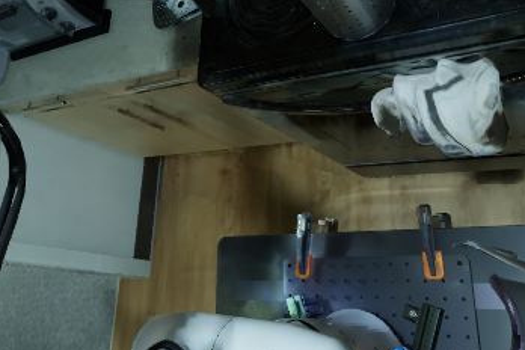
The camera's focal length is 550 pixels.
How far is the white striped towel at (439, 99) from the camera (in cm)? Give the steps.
Real span ≈ 13.9 cm
Edge pixels: (438, 61), (441, 150)
Span in the image = √((441 − 438)² + (150 − 61)²) = 89 px
Distance = focal length × real span ÷ span in the image = 550 × 13.9 ÷ 89 = 85.9 cm
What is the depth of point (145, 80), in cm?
139.0
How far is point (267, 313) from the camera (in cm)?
98.7
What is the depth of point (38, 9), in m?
1.324
